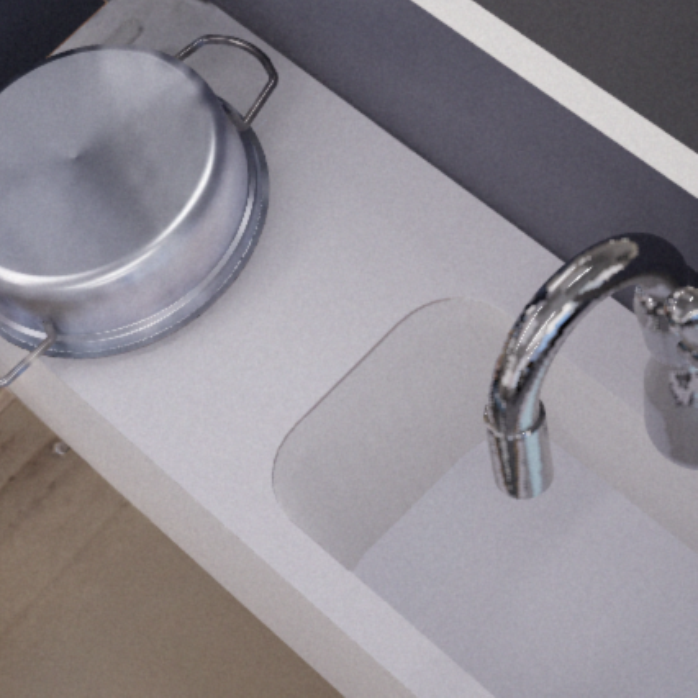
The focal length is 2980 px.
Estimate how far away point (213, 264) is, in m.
0.870
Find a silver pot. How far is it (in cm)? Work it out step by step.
Pixel: (102, 140)
Opposite edges: (95, 358), (115, 44)
Span in the image = √((115 - 95)² + (358 - 44)²) = 315 px
Real span ≈ 9.6 cm
Distance from the camera = focal length · real span / span in the image = 2980 · 9.6 / 315 = 90.8 cm
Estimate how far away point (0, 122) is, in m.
0.894
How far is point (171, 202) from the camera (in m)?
0.858
